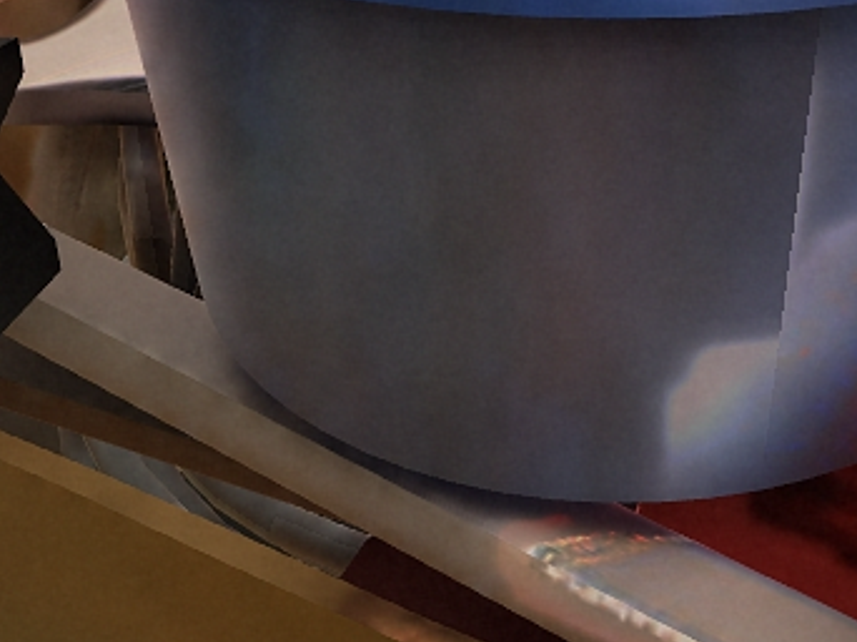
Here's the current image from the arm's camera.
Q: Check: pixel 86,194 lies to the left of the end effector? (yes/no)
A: yes
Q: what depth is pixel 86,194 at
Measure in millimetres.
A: Its depth is about 216 mm.
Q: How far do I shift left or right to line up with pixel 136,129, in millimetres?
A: Roughly 68 mm left.
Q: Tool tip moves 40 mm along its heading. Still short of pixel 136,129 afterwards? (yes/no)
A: yes
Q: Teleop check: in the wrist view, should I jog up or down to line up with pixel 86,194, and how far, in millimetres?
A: Estimate: 36 mm down.
